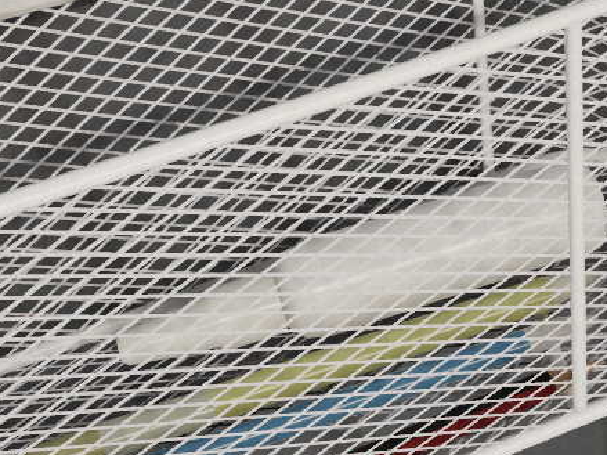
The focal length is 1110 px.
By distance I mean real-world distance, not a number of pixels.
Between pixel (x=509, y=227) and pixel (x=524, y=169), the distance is 6 centimetres.
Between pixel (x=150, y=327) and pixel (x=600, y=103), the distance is 13 centimetres.
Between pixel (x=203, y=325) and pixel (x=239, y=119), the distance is 11 centimetres.
